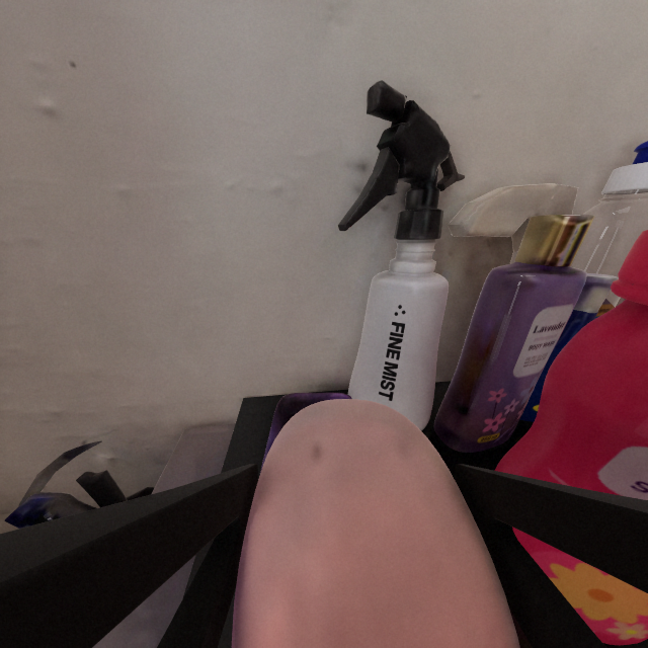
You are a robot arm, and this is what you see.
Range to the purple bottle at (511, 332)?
Maybe 0.139 meters.
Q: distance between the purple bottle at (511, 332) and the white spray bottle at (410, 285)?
Estimated: 0.070 meters.
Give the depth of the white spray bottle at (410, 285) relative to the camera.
It's roughly 0.153 meters from the lens.
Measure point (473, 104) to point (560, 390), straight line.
Around 0.214 meters.
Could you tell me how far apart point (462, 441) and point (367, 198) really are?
Best guess: 0.203 meters.
